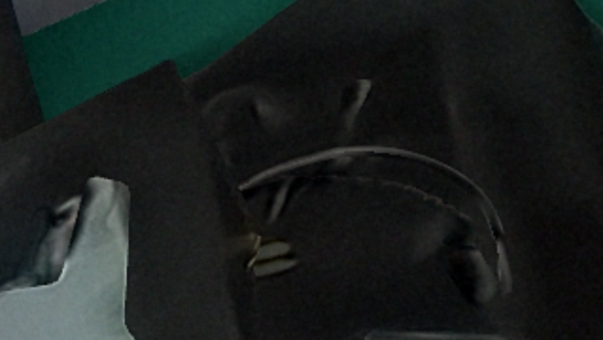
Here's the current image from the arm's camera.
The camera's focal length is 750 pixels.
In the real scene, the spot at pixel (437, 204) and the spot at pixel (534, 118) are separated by 0.03 m, point to point.
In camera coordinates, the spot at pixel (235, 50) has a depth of 0.23 m.
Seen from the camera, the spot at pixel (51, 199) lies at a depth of 0.21 m.
